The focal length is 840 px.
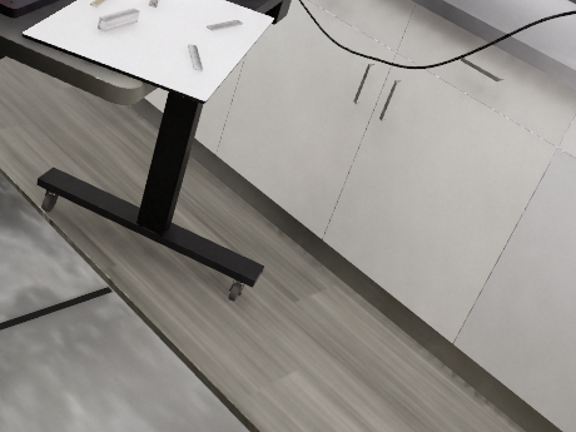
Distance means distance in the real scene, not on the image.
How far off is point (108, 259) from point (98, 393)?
1.84 metres

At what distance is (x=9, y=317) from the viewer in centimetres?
43.3

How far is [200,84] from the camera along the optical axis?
0.84m

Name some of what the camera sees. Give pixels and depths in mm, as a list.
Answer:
- white board [149,45]: 879 mm

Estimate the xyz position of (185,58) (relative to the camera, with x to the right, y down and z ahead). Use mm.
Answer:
(-108, -167, 880)

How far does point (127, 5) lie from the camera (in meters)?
0.95

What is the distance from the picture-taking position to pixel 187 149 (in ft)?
6.80

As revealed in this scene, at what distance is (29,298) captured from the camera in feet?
1.47

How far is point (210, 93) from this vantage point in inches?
32.53

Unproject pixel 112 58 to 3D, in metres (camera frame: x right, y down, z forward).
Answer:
(-0.176, -0.157, 0.827)

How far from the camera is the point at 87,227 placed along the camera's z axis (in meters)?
2.29

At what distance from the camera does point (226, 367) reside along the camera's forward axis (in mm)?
2010
